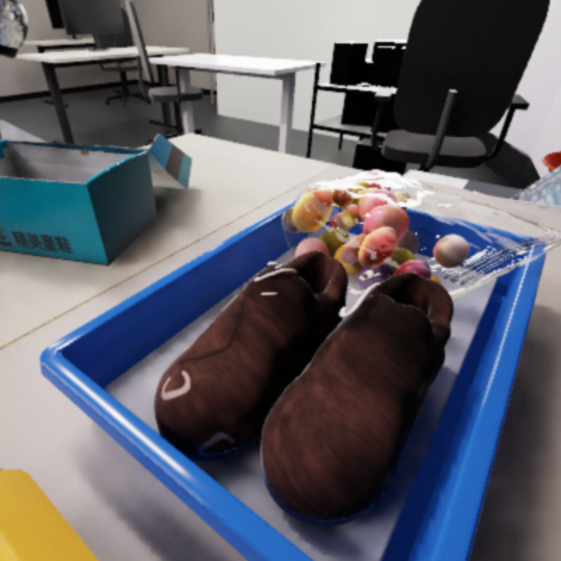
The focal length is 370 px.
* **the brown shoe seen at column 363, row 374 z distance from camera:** 20.0 centimetres.
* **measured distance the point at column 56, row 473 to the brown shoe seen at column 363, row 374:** 20.1 centimetres.
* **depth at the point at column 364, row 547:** 17.7 centimetres.
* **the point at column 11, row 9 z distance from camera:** 43.6 centimetres.
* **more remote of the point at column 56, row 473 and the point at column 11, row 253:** The point at column 11, row 253.
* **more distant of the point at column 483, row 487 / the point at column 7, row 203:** The point at column 7, row 203.
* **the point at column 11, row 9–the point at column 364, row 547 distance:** 64.8 centimetres.
